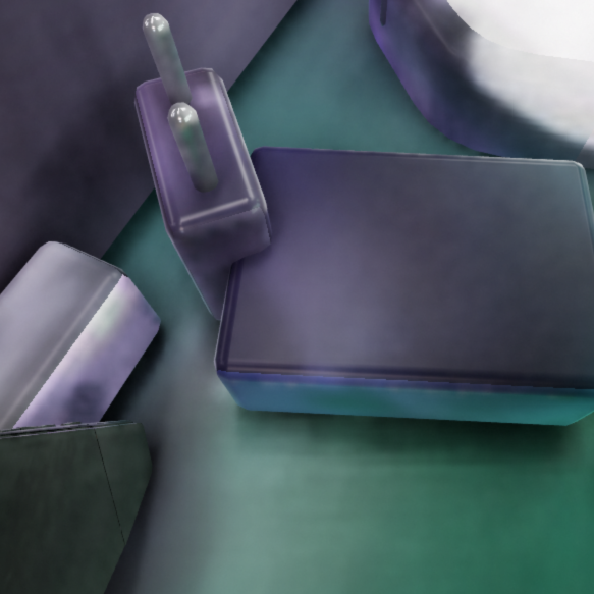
### Can you tell how far the spot at (189, 267) is from the camera, in centimetres?
9.7

### which is deeper the spot at (228, 87) or the spot at (196, 358)
spot at (228, 87)

### Tell me the distance from the camera to the spot at (18, 322). Measure in centimetres.
9.7

### Give the 3D distance separating the spot at (199, 75) and the spot at (189, 267). Measure in centimetres.
3.4

### Could you work out the distance between the spot at (79, 170) and the spot at (228, 87), in centimetres?
5.1

### How far is the spot at (112, 317) located from the spot at (18, 322), in centimetres?
1.4

### From where this photo was taken, how far away is the spot at (79, 170), in centimetres?
10.9

